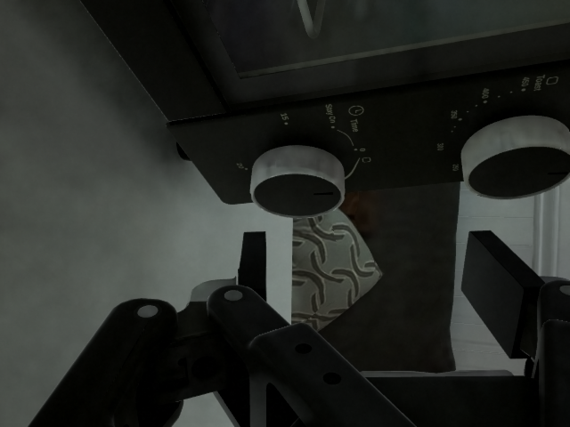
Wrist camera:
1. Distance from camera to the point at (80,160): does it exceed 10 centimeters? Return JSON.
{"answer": true}
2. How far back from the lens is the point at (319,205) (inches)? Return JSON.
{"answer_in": 9.0}
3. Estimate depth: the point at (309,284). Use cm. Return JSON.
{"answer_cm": 125.5}
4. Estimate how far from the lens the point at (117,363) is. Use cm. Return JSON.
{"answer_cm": 9.4}
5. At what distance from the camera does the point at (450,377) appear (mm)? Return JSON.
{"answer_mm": 95}
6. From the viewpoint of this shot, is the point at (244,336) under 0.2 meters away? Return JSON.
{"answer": true}
